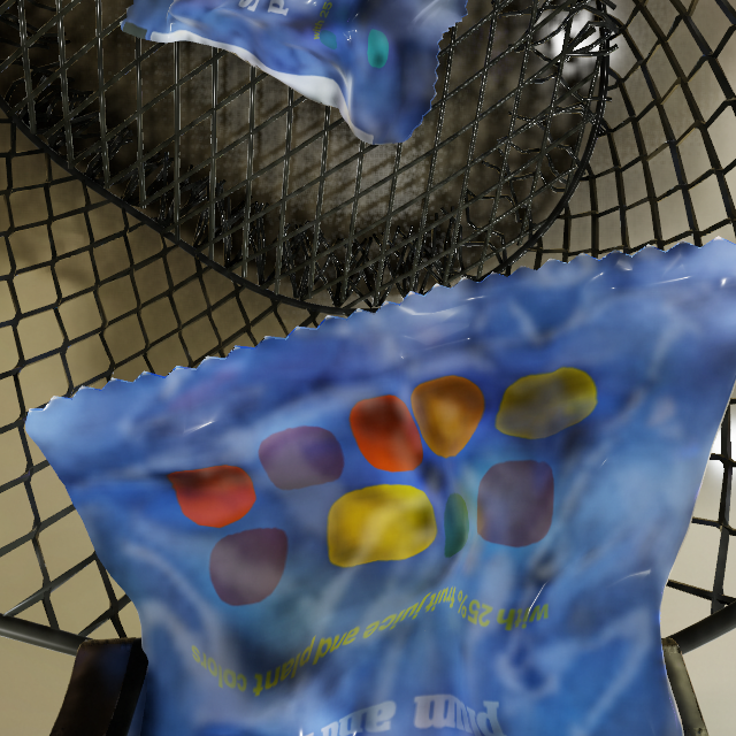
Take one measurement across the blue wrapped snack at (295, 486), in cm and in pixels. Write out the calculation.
Physical span ≈ 6.1 cm
Opposite edges: (64, 486), (701, 486)
Span in pixels = 701 − 64 = 637 px
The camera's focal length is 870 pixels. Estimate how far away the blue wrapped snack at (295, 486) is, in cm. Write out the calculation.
Depth = focal length × physical span / span in pixels = 870 × 6.1 / 637 = 8.3 cm
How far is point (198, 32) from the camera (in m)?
0.168
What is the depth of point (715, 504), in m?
0.259
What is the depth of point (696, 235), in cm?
15.5
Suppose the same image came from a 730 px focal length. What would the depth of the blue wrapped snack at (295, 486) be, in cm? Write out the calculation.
Depth = focal length × physical span / span in pixels = 730 × 6.1 / 637 = 7.0 cm
